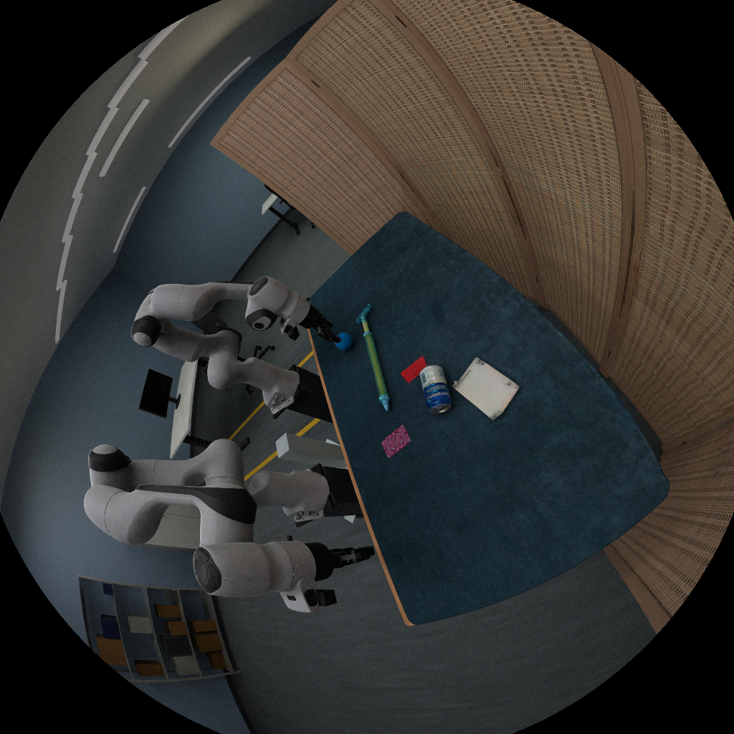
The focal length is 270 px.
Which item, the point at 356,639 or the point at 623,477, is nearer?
the point at 623,477

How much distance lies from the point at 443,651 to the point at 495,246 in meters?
2.128

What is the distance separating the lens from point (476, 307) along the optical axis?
730mm

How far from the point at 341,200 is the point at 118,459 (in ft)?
4.260

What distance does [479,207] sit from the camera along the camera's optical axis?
0.911m

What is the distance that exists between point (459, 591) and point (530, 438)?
15.91 inches

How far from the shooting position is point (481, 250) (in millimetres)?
1207

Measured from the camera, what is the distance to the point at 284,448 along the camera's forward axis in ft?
3.290

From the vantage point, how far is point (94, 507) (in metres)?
0.288

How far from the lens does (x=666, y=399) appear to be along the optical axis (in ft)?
1.701

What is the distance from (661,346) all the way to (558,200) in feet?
1.685

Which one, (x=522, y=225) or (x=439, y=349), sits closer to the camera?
(x=439, y=349)

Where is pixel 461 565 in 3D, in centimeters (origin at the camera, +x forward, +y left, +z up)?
(49.2, -22.3, -46.4)

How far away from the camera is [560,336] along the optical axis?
544 mm

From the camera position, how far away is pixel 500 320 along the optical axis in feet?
2.190

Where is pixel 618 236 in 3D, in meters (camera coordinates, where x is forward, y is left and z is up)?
(0.390, -0.590, 0.306)

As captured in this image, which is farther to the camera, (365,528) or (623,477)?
(365,528)
